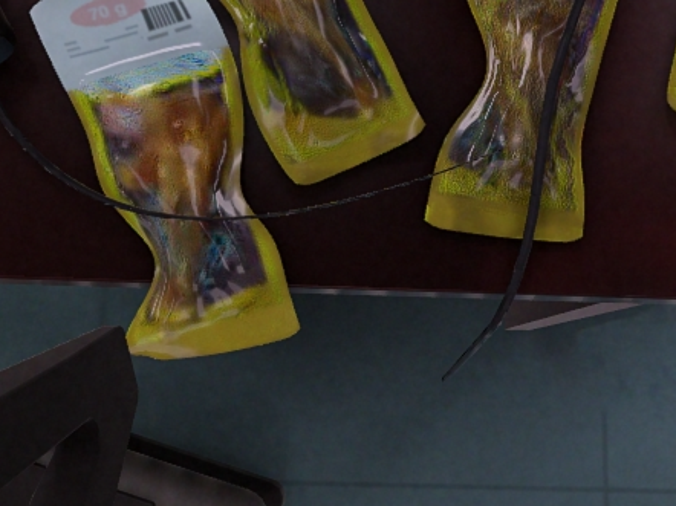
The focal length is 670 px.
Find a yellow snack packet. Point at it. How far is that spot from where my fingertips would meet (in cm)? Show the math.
Where the fingertips would meet: at (420, 358), depth ≈ 10.5 cm
Yellow snack packet: at (360, 109), depth ≈ 30.6 cm
Forward = object depth - fingertip depth = 30.6 - 10.5 = 20.1 cm
Right of the fingertips ≈ -1.5 cm
Down from the fingertips ≈ -8.8 cm
Straight-line distance = √(forward² + right² + down²) = √(20.1² + (-1.5)² + (-8.8)²) = 22.0 cm
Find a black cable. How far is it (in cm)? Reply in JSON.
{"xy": [575, 17], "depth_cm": 27.7}
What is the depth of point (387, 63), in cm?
30.8
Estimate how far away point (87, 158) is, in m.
0.314
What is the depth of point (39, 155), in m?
0.293
